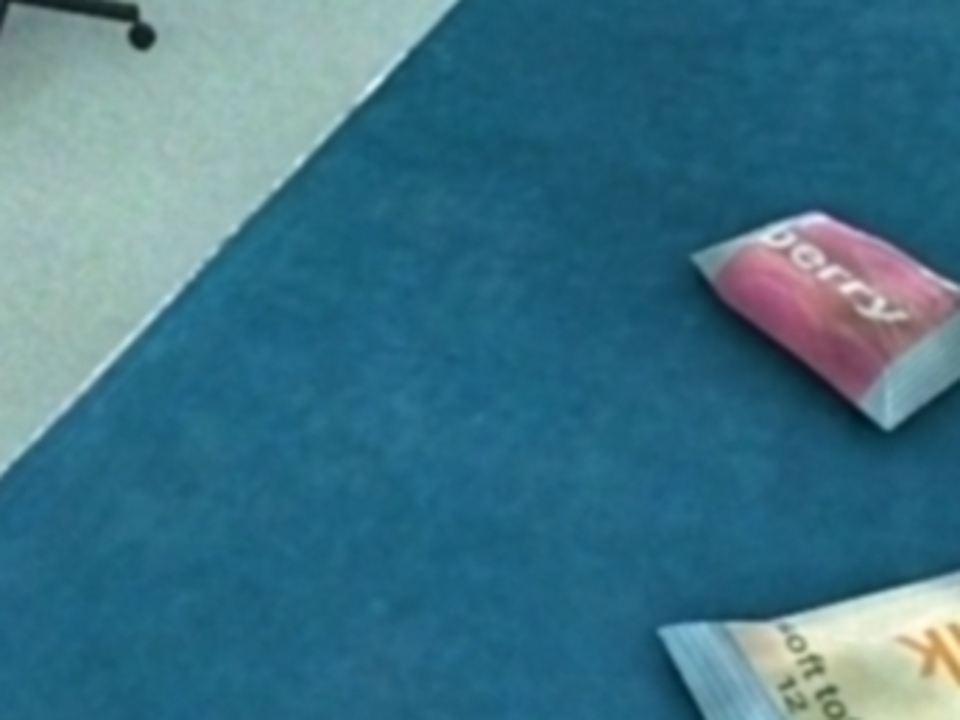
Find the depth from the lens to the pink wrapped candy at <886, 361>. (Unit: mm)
181 mm.
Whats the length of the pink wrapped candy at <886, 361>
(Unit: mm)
52 mm.
